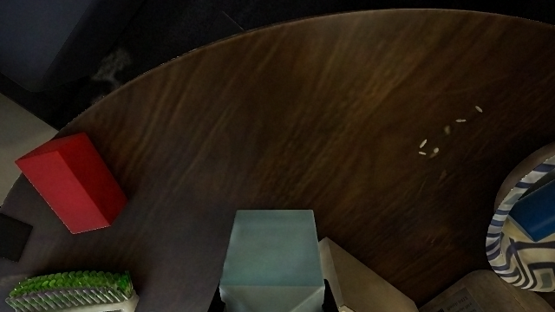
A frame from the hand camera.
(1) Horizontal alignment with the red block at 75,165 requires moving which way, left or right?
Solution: left
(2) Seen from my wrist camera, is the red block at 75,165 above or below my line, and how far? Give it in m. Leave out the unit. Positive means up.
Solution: 0.068
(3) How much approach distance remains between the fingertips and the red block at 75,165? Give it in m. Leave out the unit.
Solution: 0.023
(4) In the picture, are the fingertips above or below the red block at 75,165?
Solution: below
